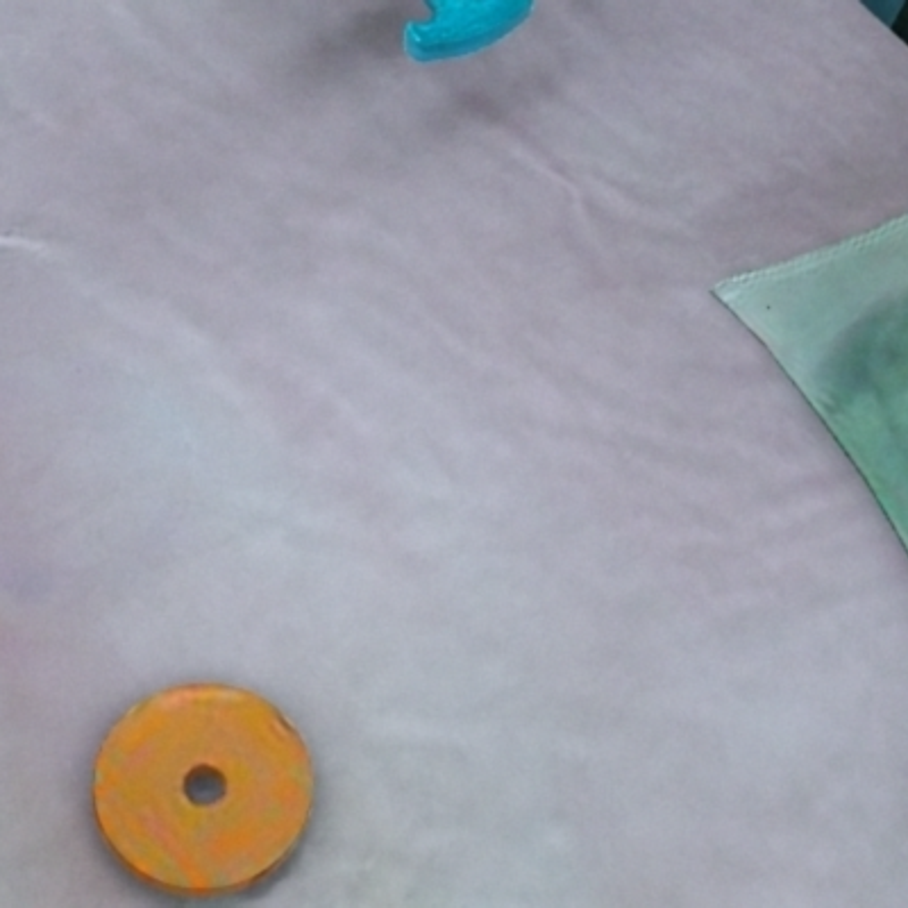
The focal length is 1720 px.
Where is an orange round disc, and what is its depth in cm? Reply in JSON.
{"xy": [216, 718], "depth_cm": 71.2}
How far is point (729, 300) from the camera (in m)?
0.886
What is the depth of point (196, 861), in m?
0.681
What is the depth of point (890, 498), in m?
0.837
